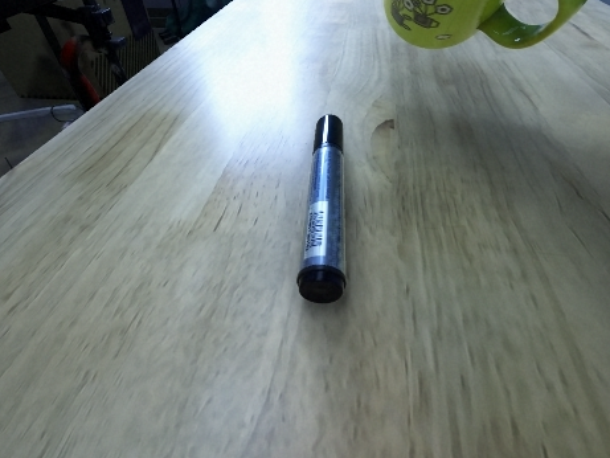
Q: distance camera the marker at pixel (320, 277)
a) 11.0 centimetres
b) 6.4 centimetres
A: a) 11.0 centimetres
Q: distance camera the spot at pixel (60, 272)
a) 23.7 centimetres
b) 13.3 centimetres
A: b) 13.3 centimetres
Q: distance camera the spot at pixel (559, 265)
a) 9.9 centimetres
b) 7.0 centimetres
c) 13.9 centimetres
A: c) 13.9 centimetres
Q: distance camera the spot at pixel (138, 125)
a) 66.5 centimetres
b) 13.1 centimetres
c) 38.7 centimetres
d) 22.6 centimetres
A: d) 22.6 centimetres
